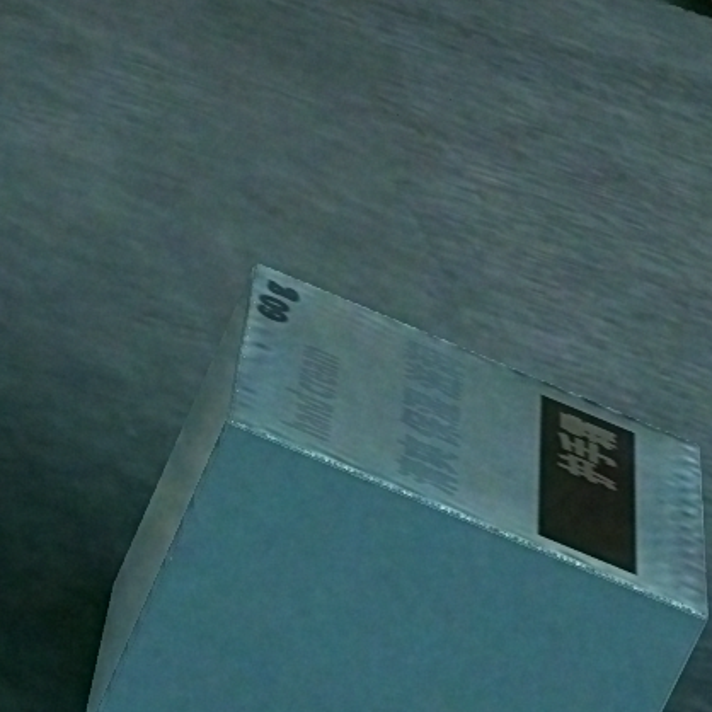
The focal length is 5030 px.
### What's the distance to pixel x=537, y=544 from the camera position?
Depth: 32.3 inches.

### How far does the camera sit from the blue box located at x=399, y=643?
The depth is 32.6 inches.

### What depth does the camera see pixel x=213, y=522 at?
Around 32.3 inches.

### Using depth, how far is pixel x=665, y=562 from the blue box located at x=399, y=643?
Straight line: 1.8 inches.

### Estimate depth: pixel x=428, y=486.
Estimated at 32.4 inches.

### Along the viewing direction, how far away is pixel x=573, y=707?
Looks like 32.6 inches.

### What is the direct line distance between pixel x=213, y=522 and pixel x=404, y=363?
Somewhere around 2.3 inches.

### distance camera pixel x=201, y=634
Roughly 32.6 inches.

